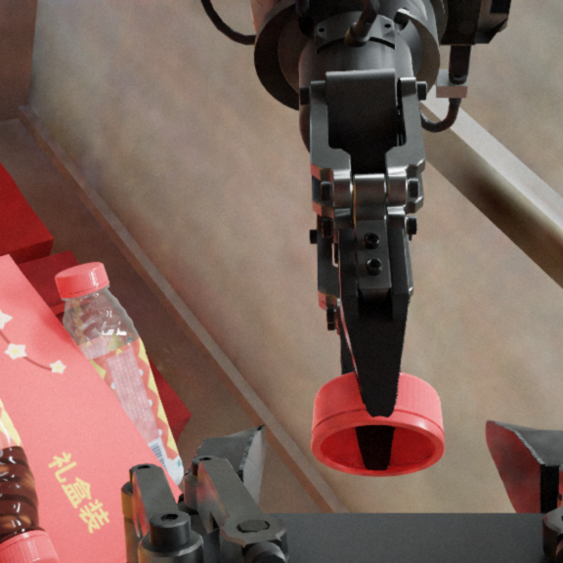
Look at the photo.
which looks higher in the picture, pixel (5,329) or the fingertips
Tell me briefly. Pixel (5,329) is higher in the picture.
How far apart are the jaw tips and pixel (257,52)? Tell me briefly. The fingertips are 18.7 centimetres from pixel (257,52).
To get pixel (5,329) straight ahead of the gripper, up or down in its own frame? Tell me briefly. The gripper should go down.
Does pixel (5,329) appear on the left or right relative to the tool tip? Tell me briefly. Easy: left.
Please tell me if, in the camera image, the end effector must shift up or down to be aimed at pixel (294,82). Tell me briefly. I'd say up.
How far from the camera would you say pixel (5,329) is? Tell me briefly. Looks like 58.2 centimetres.
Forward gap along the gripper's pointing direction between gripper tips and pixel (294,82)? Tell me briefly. It's 12.4 centimetres.
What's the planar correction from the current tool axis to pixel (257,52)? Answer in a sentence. It's 4.6 centimetres left and 13.8 centimetres up in the gripper's frame.
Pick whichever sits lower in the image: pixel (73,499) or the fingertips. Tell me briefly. In the image, pixel (73,499) appears lower than the fingertips.
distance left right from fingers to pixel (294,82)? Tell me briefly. 3.0 centimetres left, more or less.
